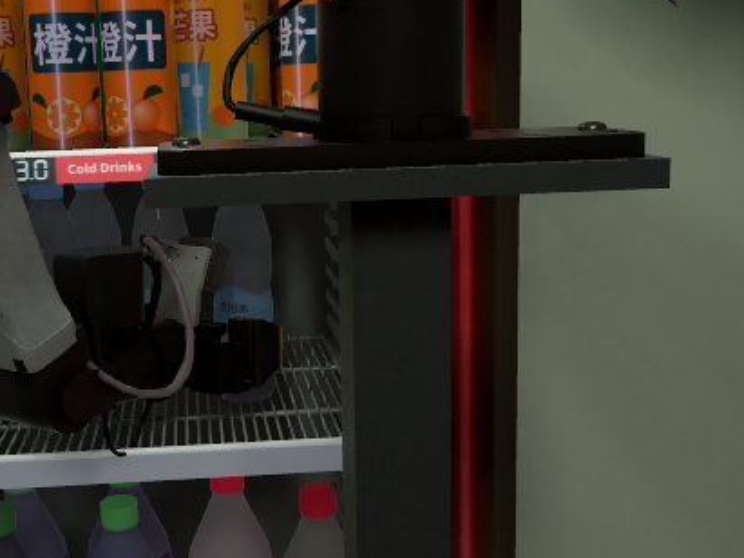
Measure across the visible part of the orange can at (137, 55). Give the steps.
Physical span ~ 5.4 cm
Edges: (101, 58), (171, 54)
Span in pixels = sqrt((171 - 101)**2 + (58 - 54)**2) = 70 px
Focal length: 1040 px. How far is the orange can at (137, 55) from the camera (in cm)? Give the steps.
Distance = focal length * physical span / span in pixels = 1040 * 5.4 / 70 = 80.2 cm
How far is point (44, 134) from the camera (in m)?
0.803
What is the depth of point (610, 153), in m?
0.419
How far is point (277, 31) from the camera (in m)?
0.945
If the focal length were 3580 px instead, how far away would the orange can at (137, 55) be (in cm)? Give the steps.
Distance = focal length * physical span / span in pixels = 3580 * 5.4 / 70 = 276.2 cm
